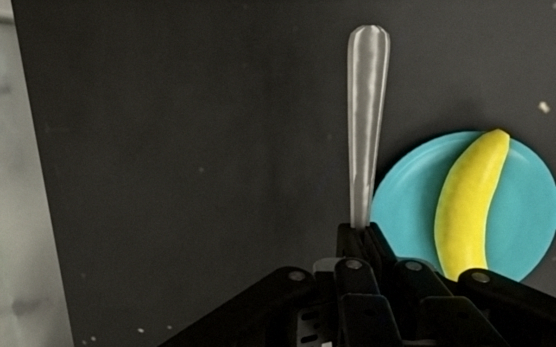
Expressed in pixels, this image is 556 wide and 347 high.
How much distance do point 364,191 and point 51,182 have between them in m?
0.172

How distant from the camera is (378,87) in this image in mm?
150

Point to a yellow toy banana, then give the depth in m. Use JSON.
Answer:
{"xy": [478, 164], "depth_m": 0.182}

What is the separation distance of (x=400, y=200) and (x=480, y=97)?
0.066 meters

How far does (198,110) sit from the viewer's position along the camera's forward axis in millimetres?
202

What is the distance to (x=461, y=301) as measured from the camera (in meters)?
0.097

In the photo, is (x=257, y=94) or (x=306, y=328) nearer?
(x=306, y=328)

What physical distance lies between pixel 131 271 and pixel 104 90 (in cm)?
10.6

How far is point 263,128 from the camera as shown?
0.667 ft

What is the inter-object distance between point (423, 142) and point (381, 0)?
7.4 centimetres

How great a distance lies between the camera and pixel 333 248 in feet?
0.727

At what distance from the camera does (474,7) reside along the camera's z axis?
18.4 cm

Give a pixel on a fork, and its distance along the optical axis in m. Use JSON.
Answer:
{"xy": [373, 51], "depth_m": 0.147}

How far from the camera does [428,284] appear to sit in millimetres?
111

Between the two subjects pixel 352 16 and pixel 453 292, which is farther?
pixel 352 16

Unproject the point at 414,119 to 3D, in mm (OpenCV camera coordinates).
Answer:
(71, -28, 200)

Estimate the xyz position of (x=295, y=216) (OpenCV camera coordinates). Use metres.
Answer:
(0.010, 0.024, 0.217)

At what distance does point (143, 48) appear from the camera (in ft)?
0.635

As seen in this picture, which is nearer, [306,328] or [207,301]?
[306,328]
